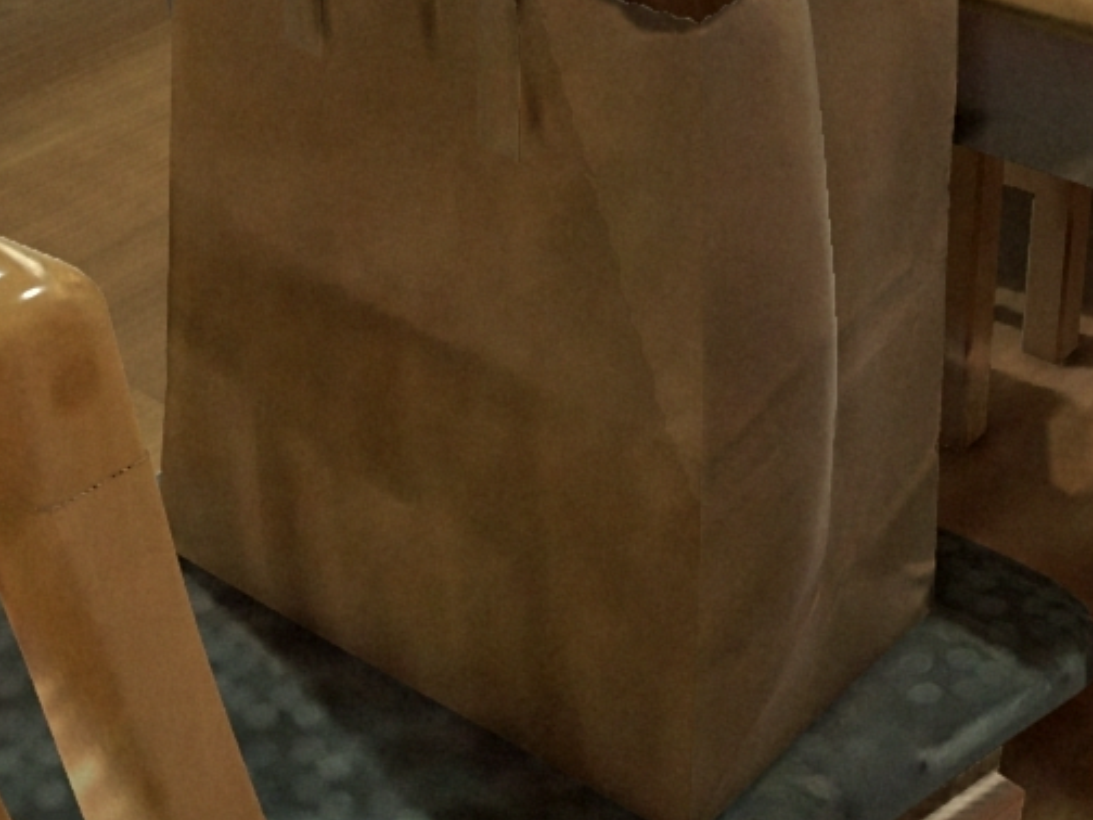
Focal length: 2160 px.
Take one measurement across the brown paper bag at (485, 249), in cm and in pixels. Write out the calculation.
Actual size ≈ 32.2 cm
Edge pixels: (169, 242), (945, 260)
Size in the image = √((945 - 169)² + (260 - 242)²) = 776 px
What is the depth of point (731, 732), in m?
0.823
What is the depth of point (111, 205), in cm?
225.1
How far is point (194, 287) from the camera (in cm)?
91.0
